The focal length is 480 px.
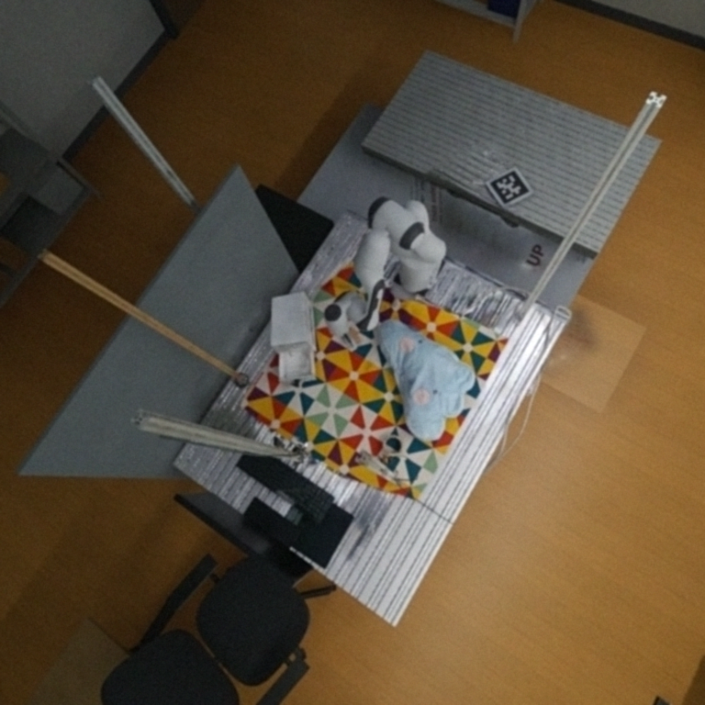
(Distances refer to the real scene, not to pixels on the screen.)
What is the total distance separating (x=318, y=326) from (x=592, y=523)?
1.84 m

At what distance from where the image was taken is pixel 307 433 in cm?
220.3

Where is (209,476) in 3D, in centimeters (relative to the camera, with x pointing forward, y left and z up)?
(221.0, 65.3, -56.9)

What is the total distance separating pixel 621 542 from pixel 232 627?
80.85 inches

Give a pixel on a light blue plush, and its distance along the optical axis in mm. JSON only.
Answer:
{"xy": [435, 369], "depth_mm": 2080}

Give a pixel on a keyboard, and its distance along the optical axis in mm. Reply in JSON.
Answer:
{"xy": [313, 505], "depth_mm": 2100}

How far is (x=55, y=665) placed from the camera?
2.10 m

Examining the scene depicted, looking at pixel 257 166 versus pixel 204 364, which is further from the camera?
pixel 257 166

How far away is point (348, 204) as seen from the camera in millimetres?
2857

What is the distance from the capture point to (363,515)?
6.831ft

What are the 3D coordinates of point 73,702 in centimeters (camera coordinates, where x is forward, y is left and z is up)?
(204.9, 118.1, -148.5)

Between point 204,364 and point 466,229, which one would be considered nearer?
point 204,364

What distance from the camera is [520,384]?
2.15 meters

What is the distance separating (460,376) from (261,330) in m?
1.01

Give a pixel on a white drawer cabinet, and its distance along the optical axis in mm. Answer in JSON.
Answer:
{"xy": [284, 329], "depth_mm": 2142}

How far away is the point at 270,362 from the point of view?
2.32m

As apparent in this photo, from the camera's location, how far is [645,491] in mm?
2644

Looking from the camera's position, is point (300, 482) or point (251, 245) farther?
point (300, 482)

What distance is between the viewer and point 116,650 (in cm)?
208.3

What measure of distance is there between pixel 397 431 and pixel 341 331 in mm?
540
